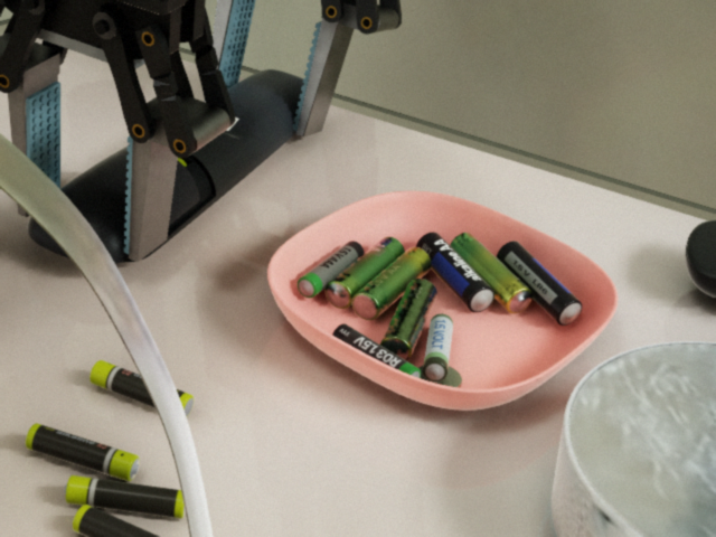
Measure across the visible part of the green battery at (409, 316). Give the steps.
Physical span ≈ 1.4 cm
Endpoints: (396, 310), (424, 324)
Apparent span = sqrt((424 - 396)^2 + (324 - 310)^2) = 31 px
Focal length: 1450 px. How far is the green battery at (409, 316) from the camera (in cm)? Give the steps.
Depth = focal length * physical span / apparent span = 1450 * 1.4 / 31 = 65.5 cm
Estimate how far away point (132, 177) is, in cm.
61.8
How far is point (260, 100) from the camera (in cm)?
76.2
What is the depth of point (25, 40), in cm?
60.4
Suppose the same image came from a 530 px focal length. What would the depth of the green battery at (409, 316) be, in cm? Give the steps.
Depth = focal length * physical span / apparent span = 530 * 1.4 / 31 = 23.9 cm
